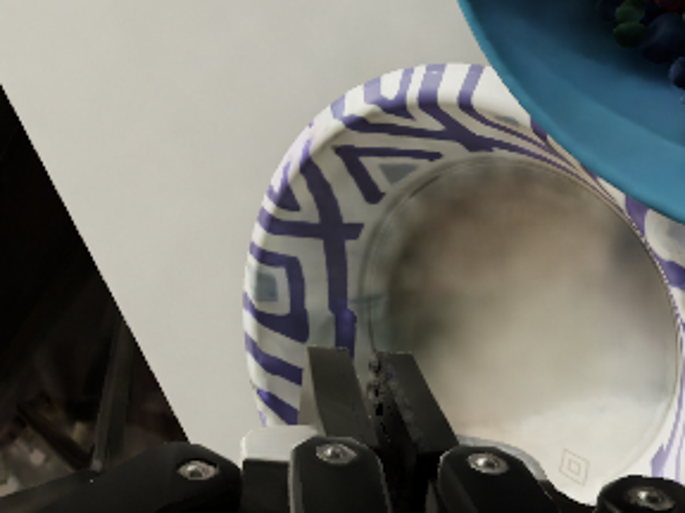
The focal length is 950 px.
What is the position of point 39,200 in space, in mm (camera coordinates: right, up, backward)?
(-452, 83, -1377)

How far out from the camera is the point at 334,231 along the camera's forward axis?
305 mm

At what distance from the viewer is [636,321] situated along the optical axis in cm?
26.4

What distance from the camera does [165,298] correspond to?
0.39 metres

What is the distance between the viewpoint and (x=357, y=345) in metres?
0.32

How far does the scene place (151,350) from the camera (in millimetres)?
404

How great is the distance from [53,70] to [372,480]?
352 millimetres

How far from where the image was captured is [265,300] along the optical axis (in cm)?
30.6

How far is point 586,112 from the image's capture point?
0.660 ft

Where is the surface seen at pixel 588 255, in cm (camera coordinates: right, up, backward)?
(6.4, 0.0, -26.9)

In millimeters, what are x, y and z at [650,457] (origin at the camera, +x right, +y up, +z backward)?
(77, -51, -263)

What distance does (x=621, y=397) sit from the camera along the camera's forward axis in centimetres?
27.0

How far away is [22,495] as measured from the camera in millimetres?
1430

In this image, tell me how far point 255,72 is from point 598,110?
16.5 cm
